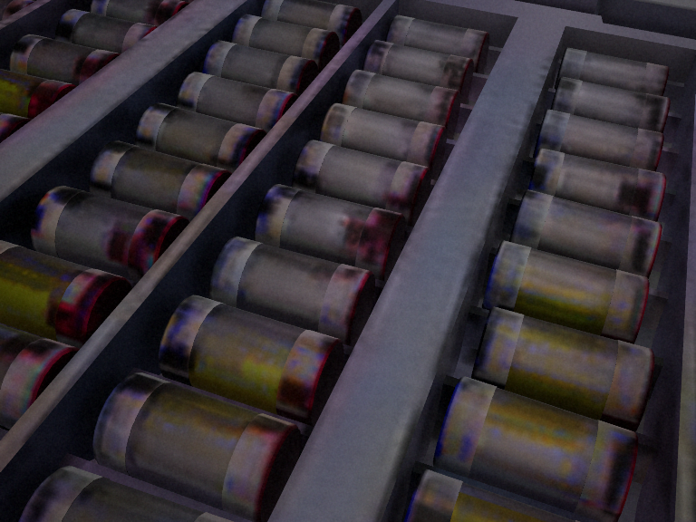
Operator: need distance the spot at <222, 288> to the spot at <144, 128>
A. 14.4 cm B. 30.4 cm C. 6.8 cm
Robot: C
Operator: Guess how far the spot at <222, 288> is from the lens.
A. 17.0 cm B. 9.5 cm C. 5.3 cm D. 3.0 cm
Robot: A
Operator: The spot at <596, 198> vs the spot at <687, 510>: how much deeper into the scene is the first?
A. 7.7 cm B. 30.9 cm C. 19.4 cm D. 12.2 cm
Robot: A
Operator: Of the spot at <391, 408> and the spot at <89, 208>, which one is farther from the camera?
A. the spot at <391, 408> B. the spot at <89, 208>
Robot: B
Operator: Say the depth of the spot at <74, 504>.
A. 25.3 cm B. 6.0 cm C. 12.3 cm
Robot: C
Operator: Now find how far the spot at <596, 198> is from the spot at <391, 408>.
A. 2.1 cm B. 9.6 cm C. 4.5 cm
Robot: B
